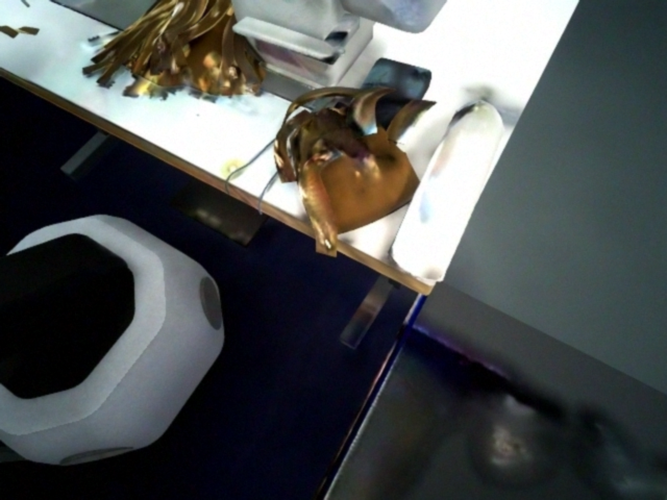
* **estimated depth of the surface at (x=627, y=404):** 63 cm.
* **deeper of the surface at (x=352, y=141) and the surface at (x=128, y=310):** The surface at (x=128, y=310).
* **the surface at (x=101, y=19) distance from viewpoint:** 56 cm.
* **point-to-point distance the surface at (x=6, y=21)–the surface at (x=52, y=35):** 9 cm.
